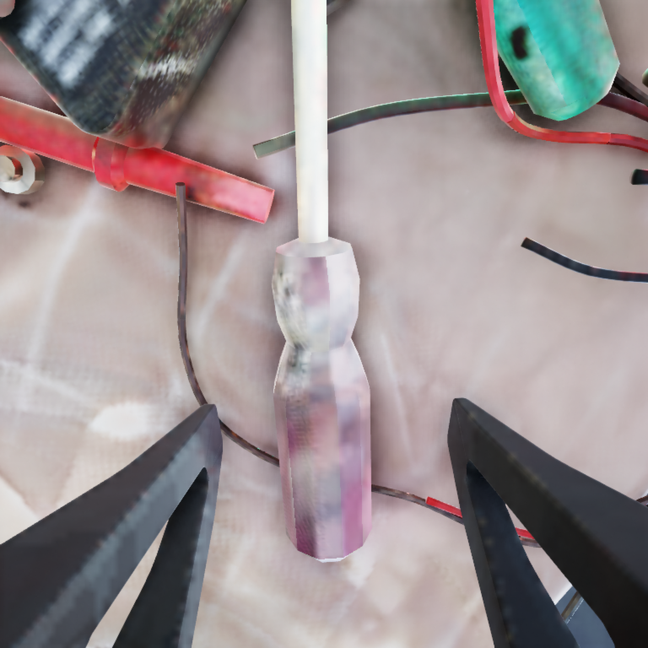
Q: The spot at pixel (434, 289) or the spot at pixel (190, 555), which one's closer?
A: The spot at pixel (190, 555).
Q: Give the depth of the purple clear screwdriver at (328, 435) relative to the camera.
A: 10.0 centimetres.
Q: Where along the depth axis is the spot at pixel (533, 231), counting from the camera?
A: 11.6 centimetres.
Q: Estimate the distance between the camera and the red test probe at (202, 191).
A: 10.4 centimetres.
